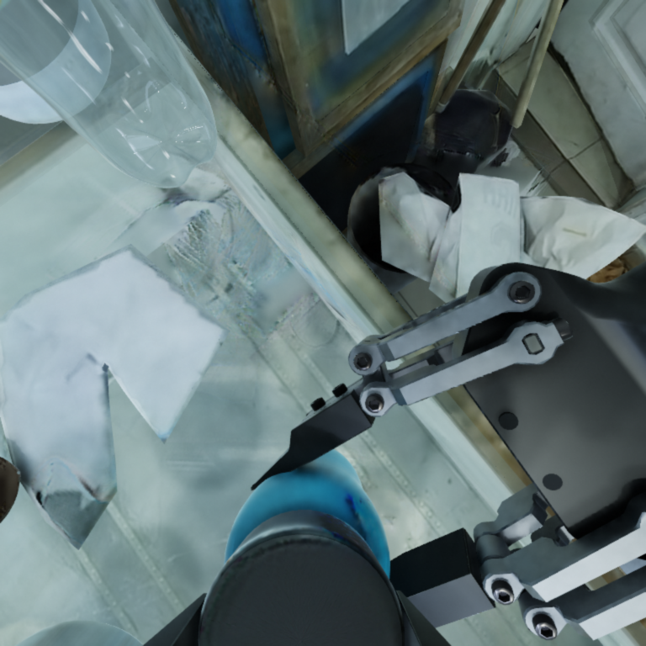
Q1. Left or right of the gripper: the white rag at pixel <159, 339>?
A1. left

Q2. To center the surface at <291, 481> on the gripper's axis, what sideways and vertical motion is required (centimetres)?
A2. 0.5 cm to the left, then 2.7 cm up

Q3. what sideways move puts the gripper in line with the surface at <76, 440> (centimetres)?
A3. 11.8 cm to the left

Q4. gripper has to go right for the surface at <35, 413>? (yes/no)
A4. no

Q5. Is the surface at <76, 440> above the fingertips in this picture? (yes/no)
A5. yes

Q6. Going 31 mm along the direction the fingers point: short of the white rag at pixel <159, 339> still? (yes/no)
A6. yes

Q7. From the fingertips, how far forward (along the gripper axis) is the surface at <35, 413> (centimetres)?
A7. about 7.2 cm

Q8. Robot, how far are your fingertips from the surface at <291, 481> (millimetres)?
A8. about 31 mm

